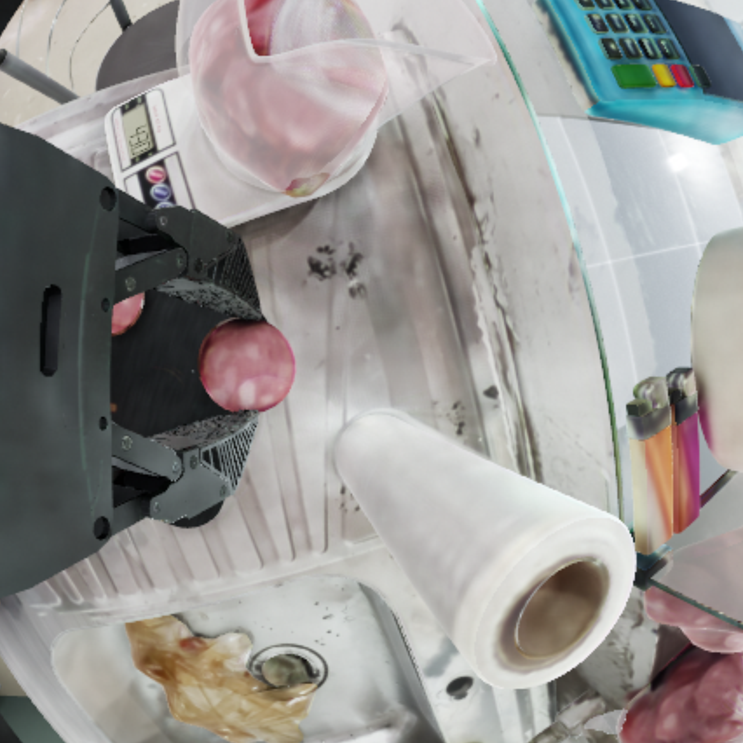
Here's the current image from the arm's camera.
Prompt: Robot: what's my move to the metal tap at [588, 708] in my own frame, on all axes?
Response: Roughly 24.0 centimetres right, 30.2 centimetres down and 6.4 centimetres forward.

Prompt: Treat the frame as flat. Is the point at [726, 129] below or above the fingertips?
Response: The point at [726, 129] appears above the fingertips in the frame.

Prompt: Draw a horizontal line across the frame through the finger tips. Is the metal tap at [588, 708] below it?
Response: Yes.

